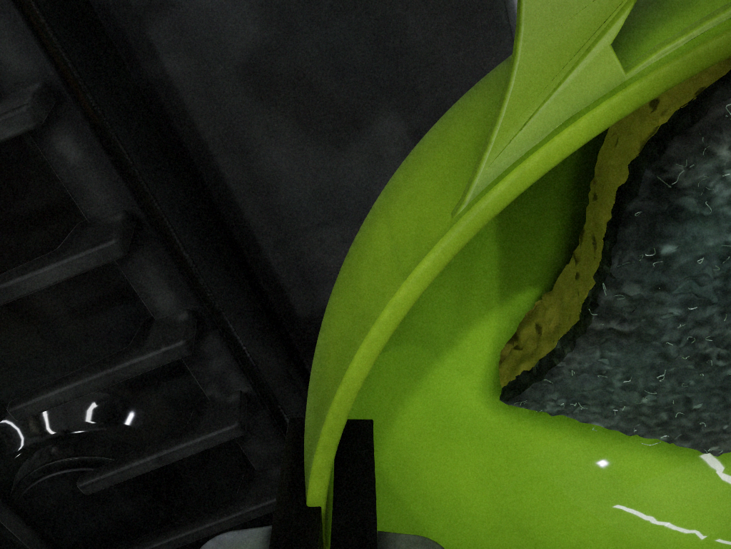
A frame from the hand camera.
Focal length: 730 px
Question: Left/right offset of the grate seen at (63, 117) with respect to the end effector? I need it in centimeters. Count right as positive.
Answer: -10.9

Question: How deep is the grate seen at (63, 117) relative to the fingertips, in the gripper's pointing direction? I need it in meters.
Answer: 0.165

